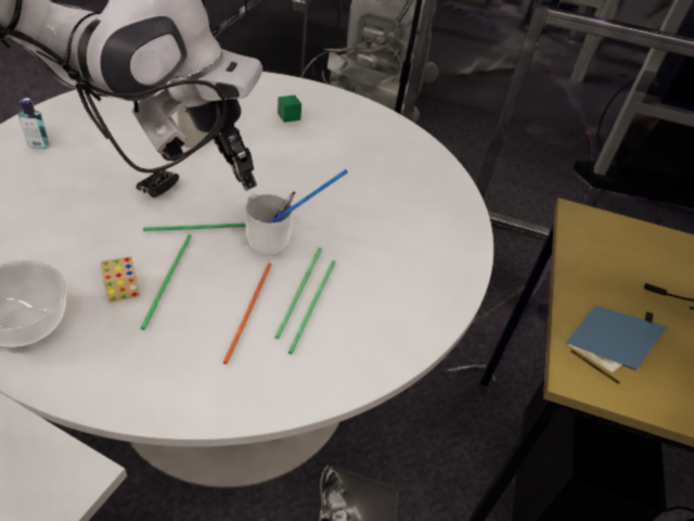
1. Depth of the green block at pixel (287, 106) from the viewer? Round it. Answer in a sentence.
The green block at pixel (287, 106) sits about 1.51 m away.
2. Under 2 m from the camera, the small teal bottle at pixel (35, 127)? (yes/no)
Yes
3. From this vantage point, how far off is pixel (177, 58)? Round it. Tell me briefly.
Close to 0.71 m.
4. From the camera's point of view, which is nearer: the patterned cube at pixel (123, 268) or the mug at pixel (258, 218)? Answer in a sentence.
The patterned cube is closer to the camera.
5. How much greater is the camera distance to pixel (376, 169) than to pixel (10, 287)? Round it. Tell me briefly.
0.44 m more distance.
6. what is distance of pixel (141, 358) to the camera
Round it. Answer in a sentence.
The depth is 0.96 m.
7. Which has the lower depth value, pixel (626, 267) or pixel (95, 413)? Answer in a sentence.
Pixel (95, 413) is nearer.
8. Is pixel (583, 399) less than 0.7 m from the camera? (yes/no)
No
